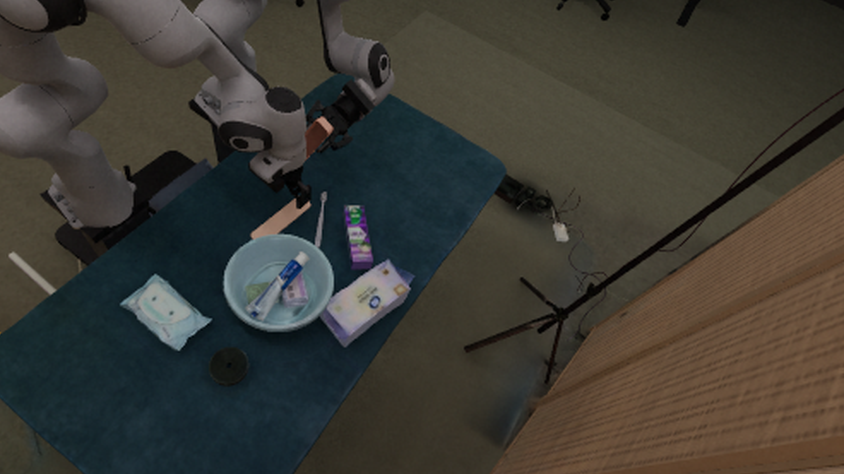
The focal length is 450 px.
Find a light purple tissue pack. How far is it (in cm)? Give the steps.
Pixel: (343, 312)
Opposite edges: (354, 280), (381, 316)
Span in pixels = √((381 − 354)² + (316 − 280)²) = 45 px
Physical span ≈ 10.8 cm
Distance = focal length × physical span / span in pixels = 450 × 10.8 / 45 = 108.0 cm
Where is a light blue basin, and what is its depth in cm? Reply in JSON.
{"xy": [264, 257], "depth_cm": 116.7}
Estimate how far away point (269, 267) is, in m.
1.178
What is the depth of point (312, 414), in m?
1.010
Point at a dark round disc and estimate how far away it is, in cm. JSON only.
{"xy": [233, 353], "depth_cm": 103.7}
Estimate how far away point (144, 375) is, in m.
1.003
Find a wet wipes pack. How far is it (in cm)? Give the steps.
Pixel: (172, 315)
Opposite edges: (138, 289), (193, 335)
Span in pixels = √((193 − 138)² + (335 − 289)²) = 72 px
Physical span ≈ 17.5 cm
Distance = focal length × physical span / span in pixels = 450 × 17.5 / 72 = 109.4 cm
